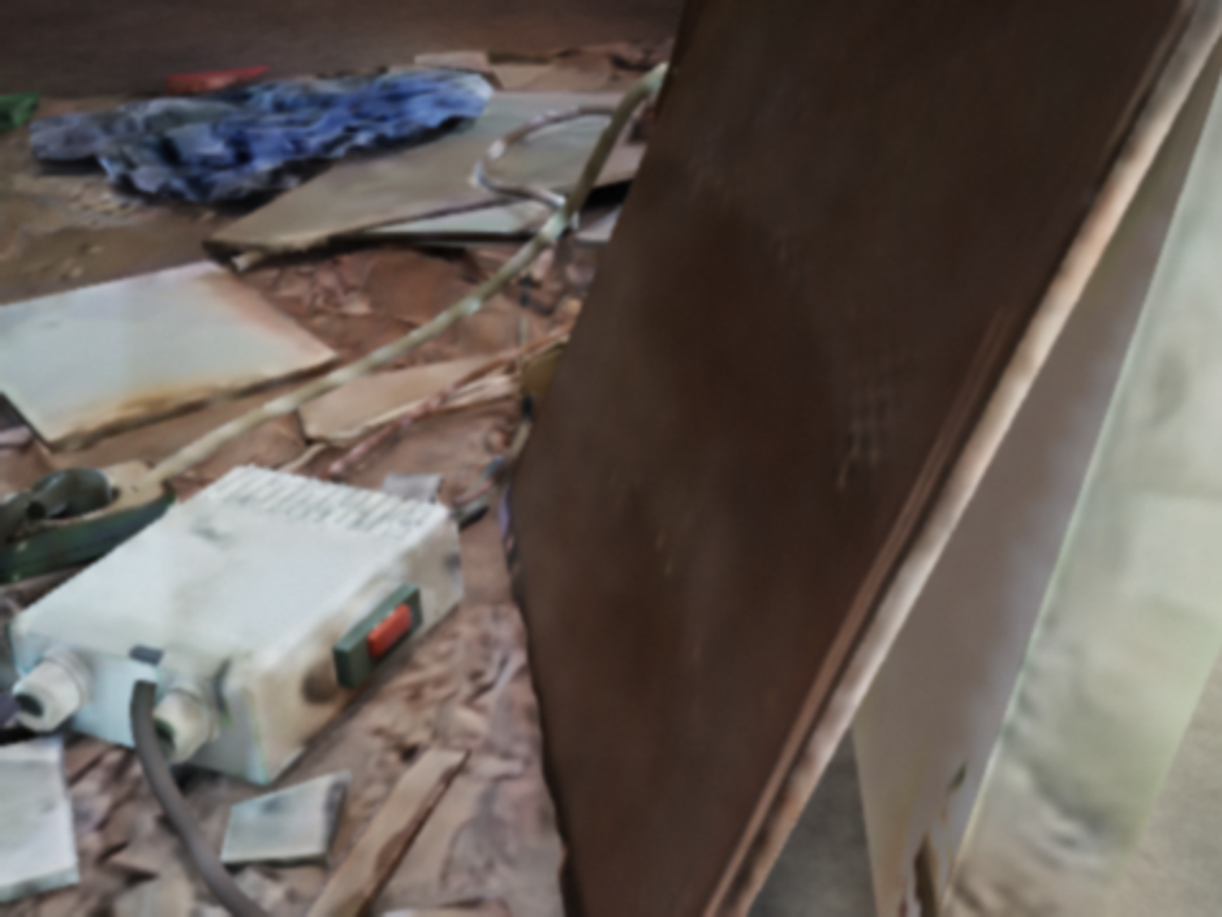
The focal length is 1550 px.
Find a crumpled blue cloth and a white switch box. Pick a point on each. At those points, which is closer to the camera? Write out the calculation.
Crumpled blue cloth: pixel (207, 154), depth: about 130.2 cm
White switch box: pixel (260, 620), depth: about 65.8 cm
Depths: 65.8 < 130.2
Closer: white switch box
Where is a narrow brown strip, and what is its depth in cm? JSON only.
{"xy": [400, 816], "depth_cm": 61.8}
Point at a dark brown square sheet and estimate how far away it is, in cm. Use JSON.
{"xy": [905, 184], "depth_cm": 48.4}
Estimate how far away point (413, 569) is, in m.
0.716
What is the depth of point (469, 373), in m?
0.983
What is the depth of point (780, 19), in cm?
63.6
